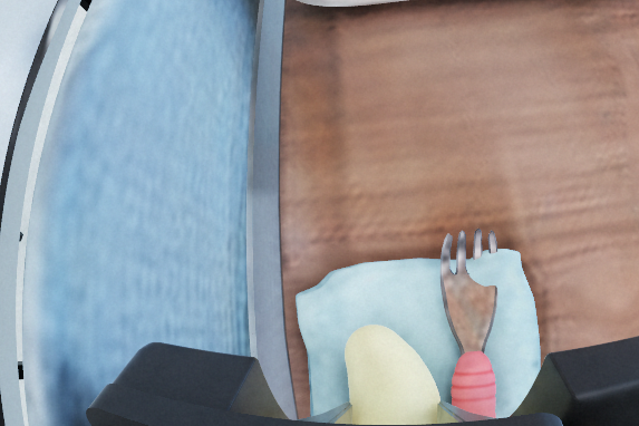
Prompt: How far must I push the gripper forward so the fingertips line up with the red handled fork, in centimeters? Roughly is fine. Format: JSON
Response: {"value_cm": 3}

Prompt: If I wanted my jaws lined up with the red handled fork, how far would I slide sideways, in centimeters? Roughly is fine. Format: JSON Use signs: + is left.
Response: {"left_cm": -4}

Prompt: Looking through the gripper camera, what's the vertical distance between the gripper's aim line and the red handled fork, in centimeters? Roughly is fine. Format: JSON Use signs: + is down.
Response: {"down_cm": -3}

